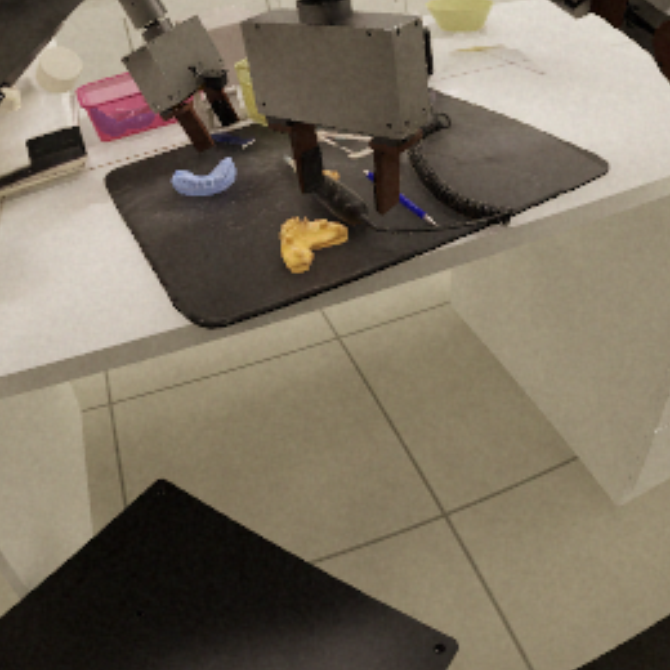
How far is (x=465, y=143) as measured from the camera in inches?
30.94

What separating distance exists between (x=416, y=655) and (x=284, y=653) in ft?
0.473

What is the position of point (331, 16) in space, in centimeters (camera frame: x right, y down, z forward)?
(0.5, -22.8, 44.9)

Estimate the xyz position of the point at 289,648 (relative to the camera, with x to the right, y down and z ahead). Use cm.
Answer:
(-3.5, 35.0, 69.7)

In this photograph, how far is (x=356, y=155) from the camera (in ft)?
2.543

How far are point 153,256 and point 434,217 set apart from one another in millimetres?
283

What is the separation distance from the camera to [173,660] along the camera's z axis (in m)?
0.684

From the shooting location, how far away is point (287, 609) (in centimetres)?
73.6

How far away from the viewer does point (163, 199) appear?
742 millimetres

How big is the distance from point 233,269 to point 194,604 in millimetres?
410

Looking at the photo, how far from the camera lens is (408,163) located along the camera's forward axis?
75.4 centimetres

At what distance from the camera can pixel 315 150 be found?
1.858 ft

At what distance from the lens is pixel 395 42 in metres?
0.427
